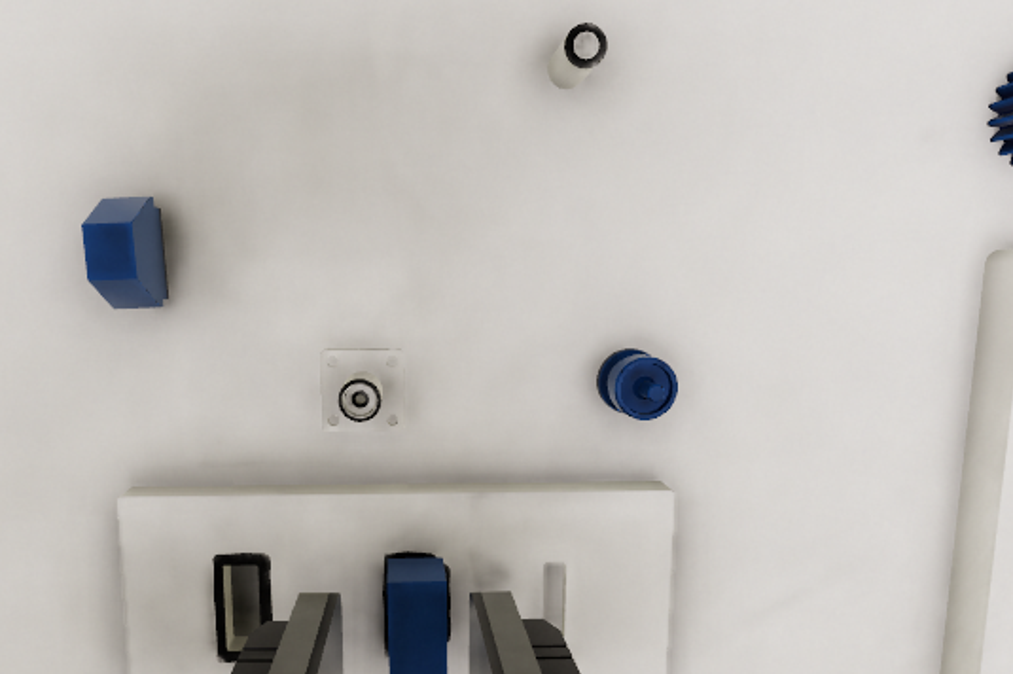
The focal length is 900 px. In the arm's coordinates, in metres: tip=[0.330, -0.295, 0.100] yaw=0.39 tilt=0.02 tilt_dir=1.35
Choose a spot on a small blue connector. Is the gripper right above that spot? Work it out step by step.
Small blue connector: pixel (646, 379)
Going straight down, the gripper lands at: (404, 607)
Offset right in the picture: about 0.049 m
Offset up in the picture: about 0.043 m
Picture right, in the arm's axes = (cos(yaw), sin(yaw)) = (cos(0.39), sin(0.39)) = (0.925, 0.380)
Picture up, in the arm's axes = (-sin(yaw), cos(yaw)) = (-0.380, 0.925)
Move = offset right * picture right + offset up * picture up = 0.049 * (0.925, 0.380) + 0.043 * (-0.380, 0.925) = (0.029, 0.058) m
New position = tip + move = (0.330, -0.295) + (0.029, 0.058) = (0.359, -0.237) m
Distance to move = sqrt(0.029^2 + 0.058^2) = 0.065 m
Lined up (within 0.02 m)? 0.065 >= 0.02, so no
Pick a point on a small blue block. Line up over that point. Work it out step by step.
Small blue block: pixel (116, 247)
Going straight down, the gripper lands at: (404, 607)
Offset right in the picture: about -0.050 m
Offset up in the picture: about 0.068 m
Picture right, in the arm's axes = (cos(yaw), sin(yaw)) = (cos(0.39), sin(0.39)) = (0.925, 0.380)
Picture up, in the arm's axes = (-sin(yaw), cos(yaw)) = (-0.380, 0.925)
Move = offset right * picture right + offset up * picture up = -0.050 * (0.925, 0.380) + 0.068 * (-0.380, 0.925) = (-0.072, 0.044) m
New position = tip + move = (0.330, -0.295) + (-0.072, 0.044) = (0.258, -0.251) m
Distance to move = sqrt((-0.072)^2 + 0.044^2) = 0.084 m
Lined up to begin with (within 0.02 m)? 0.084 >= 0.02, so no
